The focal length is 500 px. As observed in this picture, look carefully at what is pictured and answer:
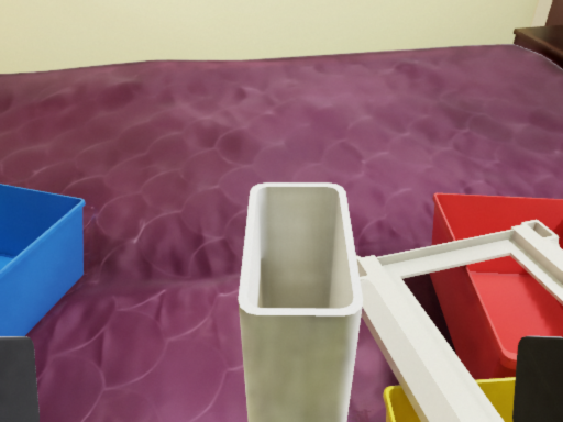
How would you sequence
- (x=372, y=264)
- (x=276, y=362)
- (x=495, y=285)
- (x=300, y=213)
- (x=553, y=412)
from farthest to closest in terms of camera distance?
(x=495, y=285) > (x=372, y=264) > (x=300, y=213) > (x=276, y=362) > (x=553, y=412)

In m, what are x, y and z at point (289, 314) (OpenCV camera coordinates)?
(0.001, 0.017, 0.079)

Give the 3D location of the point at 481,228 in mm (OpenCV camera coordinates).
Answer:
(329, 28, 821)

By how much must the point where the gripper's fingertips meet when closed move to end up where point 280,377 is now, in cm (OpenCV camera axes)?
(0.1, 0.5, 1.6)

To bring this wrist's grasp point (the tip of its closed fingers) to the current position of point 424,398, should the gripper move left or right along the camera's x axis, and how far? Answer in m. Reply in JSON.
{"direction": "right", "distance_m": 0.136}

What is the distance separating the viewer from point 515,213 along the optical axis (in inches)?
31.84

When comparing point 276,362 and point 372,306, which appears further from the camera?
point 372,306

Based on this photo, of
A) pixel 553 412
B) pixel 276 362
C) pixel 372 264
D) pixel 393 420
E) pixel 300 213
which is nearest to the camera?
pixel 553 412

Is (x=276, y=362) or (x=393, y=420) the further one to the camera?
(x=393, y=420)

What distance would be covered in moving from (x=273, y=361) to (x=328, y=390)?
0.013m

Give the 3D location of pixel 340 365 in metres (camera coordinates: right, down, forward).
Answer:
(0.010, 0.027, 0.087)

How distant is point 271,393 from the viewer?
0.302 ft

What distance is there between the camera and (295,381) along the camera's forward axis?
90 mm

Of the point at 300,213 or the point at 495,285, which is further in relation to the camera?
the point at 495,285

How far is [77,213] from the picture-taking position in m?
0.809

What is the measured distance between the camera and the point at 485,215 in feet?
2.663

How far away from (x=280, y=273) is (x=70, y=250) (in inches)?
30.56

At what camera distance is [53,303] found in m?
0.807

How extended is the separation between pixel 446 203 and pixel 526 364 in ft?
2.534

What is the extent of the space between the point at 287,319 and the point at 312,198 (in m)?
0.037

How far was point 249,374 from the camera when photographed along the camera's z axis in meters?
0.090

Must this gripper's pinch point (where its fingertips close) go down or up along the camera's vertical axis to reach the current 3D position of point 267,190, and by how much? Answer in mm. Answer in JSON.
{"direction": "up", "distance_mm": 29}

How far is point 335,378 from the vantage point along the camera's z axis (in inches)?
3.50

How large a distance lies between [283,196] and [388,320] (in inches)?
18.28

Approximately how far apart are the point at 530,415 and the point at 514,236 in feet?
2.170

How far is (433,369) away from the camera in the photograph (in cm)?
48.3

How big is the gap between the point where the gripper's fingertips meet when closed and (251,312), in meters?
0.012
